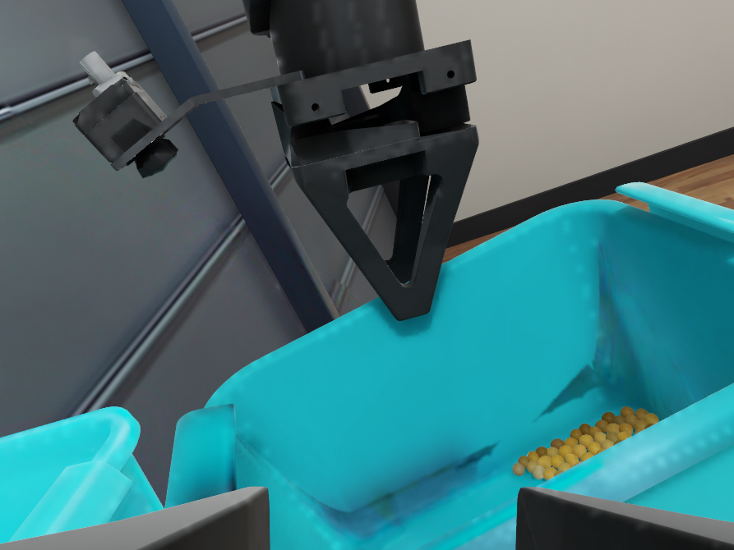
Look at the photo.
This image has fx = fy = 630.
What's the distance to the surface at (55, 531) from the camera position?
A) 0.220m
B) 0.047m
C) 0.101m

A) 0.220m

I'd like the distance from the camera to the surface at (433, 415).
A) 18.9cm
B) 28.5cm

B) 28.5cm

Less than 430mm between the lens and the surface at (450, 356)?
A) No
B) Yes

B) Yes

